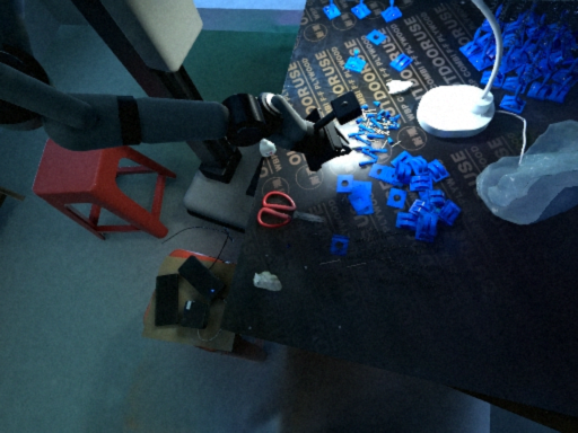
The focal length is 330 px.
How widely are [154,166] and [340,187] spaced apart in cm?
117.4

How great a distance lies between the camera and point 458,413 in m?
1.223

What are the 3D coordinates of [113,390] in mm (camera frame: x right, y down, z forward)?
(-774, 769, 1439)

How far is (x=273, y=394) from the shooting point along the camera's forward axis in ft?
4.393

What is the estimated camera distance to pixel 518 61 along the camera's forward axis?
0.749 metres

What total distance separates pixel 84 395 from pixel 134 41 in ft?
4.940

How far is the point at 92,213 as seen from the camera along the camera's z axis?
1.638 m

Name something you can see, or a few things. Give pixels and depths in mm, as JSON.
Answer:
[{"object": "red stool", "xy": [55, 186], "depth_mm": 1267}, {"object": "white desk lamp", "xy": [467, 118], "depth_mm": 701}, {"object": "blue plate", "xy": [365, 205], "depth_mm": 692}, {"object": "clear plastic bag", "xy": [545, 177], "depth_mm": 534}]

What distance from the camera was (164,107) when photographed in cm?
42.9

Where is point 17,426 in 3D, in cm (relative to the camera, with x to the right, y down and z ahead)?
(-120.6, 93.5, 145.0)

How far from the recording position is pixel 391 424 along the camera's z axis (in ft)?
4.079

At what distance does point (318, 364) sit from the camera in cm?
135.0

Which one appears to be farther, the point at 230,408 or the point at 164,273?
the point at 230,408

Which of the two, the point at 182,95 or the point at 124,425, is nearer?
the point at 182,95

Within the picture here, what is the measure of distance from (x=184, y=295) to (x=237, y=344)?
0.242 meters

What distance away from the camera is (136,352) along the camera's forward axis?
4.857 ft

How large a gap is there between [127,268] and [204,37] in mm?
1498

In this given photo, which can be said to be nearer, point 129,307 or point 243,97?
point 243,97
